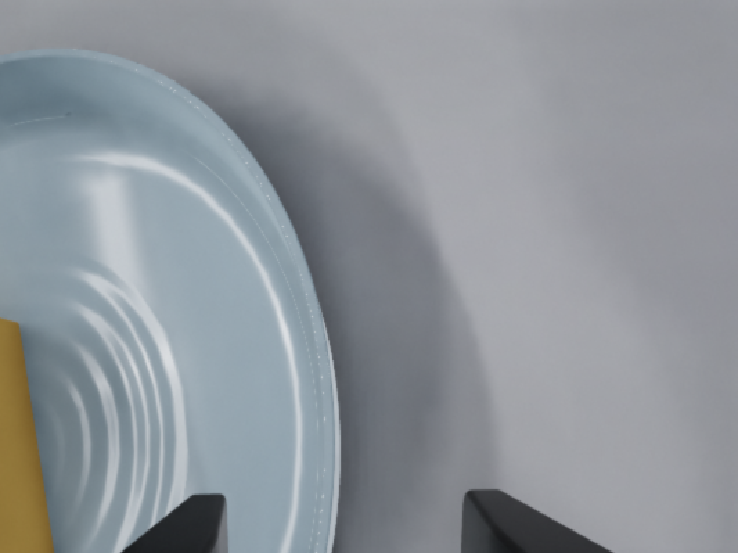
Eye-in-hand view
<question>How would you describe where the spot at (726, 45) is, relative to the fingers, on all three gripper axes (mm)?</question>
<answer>right: 69, up: 57, forward: 59</answer>
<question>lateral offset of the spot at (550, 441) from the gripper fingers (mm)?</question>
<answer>right: 38</answer>
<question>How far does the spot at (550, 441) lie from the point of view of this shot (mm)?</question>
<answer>149</answer>
